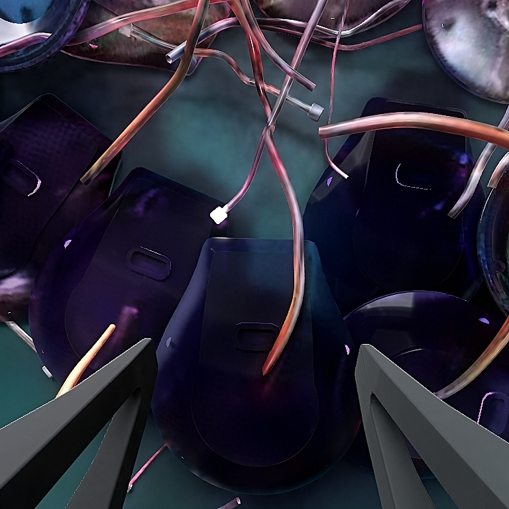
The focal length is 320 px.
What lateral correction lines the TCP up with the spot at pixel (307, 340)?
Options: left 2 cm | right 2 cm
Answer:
right 2 cm
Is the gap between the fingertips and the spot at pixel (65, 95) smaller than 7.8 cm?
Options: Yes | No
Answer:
No
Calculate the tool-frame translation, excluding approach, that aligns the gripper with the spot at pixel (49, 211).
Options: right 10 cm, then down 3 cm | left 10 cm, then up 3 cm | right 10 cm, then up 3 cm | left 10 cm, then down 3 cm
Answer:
left 10 cm, then up 3 cm
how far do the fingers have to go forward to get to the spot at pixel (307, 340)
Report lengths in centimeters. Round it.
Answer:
2 cm
